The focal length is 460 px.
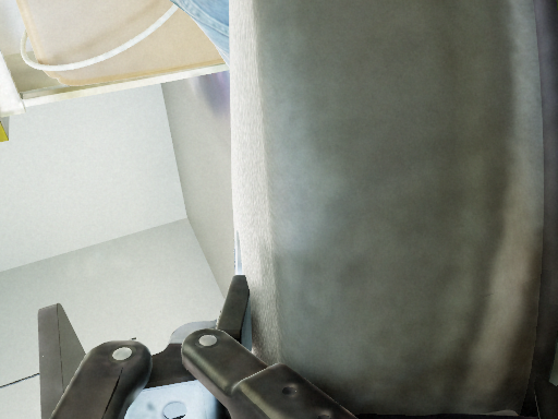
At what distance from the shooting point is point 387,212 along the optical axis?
83 mm

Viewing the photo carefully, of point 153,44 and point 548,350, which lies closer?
point 548,350

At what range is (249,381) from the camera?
0.086 m

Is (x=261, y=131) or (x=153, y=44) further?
(x=153, y=44)

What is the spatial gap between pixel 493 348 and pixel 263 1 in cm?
8.2

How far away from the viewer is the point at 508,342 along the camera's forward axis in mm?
86

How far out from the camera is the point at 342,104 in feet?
0.278

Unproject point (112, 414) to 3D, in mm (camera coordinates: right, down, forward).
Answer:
(-31, 38, 85)

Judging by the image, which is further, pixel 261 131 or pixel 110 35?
pixel 110 35

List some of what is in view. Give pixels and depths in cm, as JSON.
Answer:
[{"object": "white cable", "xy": [123, 46], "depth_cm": 53.5}]

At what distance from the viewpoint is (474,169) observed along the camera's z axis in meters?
0.082

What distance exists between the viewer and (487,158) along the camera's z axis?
0.082 m

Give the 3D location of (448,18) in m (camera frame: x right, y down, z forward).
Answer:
(0.031, -0.035, 0.083)

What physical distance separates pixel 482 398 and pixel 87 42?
61.0 centimetres

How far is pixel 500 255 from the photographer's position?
0.270 feet

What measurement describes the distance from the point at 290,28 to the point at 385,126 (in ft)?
0.089

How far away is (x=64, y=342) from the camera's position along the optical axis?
1.262 feet

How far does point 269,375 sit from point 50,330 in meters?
0.349
